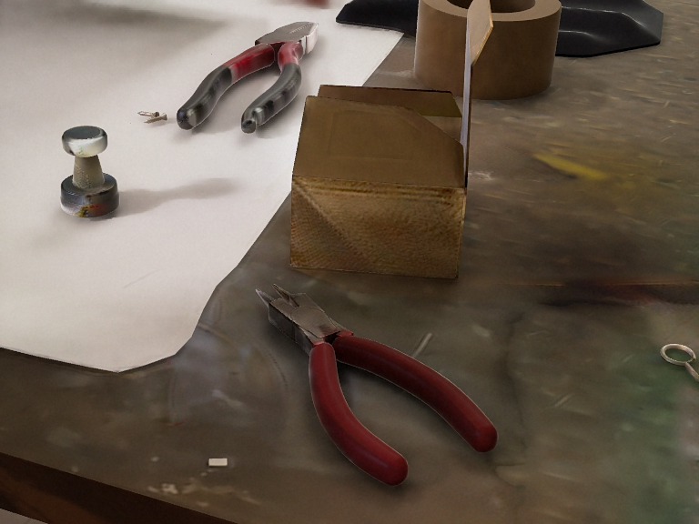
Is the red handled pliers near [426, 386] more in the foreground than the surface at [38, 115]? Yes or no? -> Yes
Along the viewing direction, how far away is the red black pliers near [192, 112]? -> 567 millimetres
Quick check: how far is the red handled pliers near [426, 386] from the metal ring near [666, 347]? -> 104 millimetres
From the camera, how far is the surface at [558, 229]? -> 499 millimetres
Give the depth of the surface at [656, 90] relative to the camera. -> 658 millimetres
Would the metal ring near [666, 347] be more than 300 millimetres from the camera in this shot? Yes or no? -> Yes
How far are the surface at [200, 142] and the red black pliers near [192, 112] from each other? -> 17 millimetres
